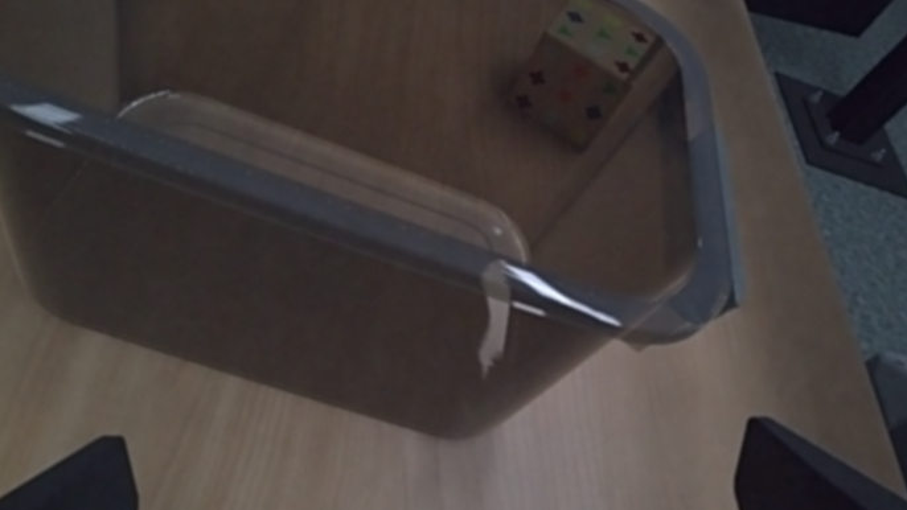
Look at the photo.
the clear plastic storage box near <372, 227> left or right of hand = left
distance from fingertips to point <106, 391> = 20.0cm
gripper advance to level with the clear plastic storage box near <372, 227> = 8.1cm
